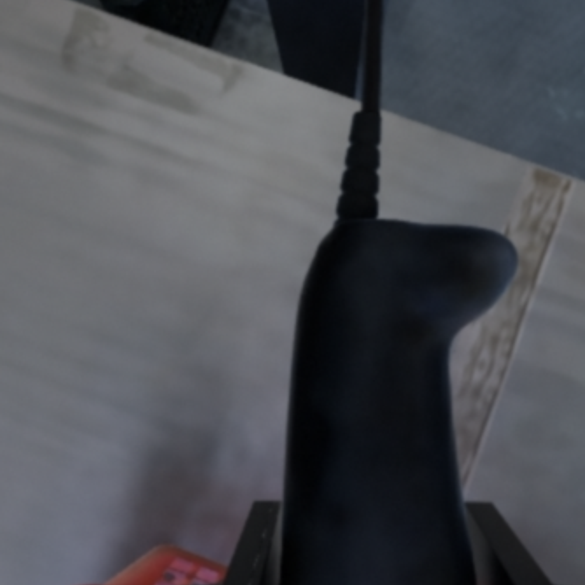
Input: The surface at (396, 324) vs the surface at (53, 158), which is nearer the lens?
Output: The surface at (396, 324).
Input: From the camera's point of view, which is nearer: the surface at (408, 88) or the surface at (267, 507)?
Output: The surface at (267, 507).
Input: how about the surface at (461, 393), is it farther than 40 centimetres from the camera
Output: No.
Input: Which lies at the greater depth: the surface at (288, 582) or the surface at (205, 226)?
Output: The surface at (205, 226).
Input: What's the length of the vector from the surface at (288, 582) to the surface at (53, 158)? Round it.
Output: 25 centimetres.
